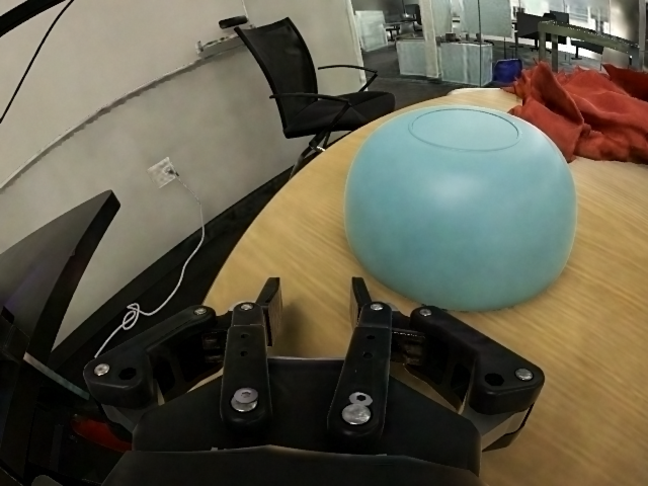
Tell me the distance between the camera and the teal bowl seen at (480, 182).
=> about 11.8 cm
What is the true 3D distance from the chair seen at (297, 104) to the teal bowl seen at (480, 182)?
=> about 131.8 cm
Compare the depth of the spot at (330, 3) and the spot at (184, 304); which is closer to the camera?
=> the spot at (184, 304)
is the spot at (16, 342) behind the chair seen at (297, 104) depth-wise
Reply YES or NO.
=> NO
Camera-wise, the spot at (287, 136) or the spot at (387, 219), which is closer?
=> the spot at (387, 219)
Looking at this photo, is the spot at (642, 149) farther from the camera than the spot at (419, 224)? Reply YES or NO.
=> YES
What's the 3D distance the spot at (387, 219) to the spot at (642, 149)?
=> about 33.2 cm
